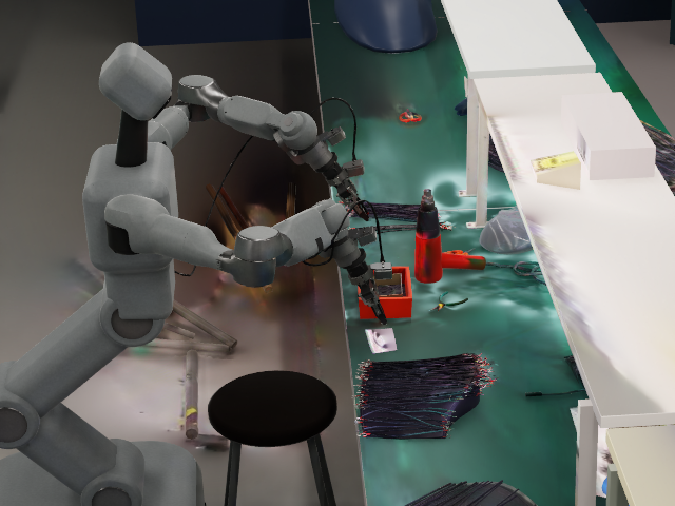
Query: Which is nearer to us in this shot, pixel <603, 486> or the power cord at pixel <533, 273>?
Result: pixel <603, 486>
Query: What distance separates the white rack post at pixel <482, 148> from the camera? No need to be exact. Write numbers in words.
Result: four hundred thirty-four centimetres
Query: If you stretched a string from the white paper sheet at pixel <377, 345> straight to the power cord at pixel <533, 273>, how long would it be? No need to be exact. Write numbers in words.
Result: fifty-two centimetres
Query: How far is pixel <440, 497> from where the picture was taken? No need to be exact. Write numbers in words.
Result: three hundred twenty-three centimetres
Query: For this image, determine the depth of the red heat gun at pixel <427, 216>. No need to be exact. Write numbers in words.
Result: four hundred six centimetres
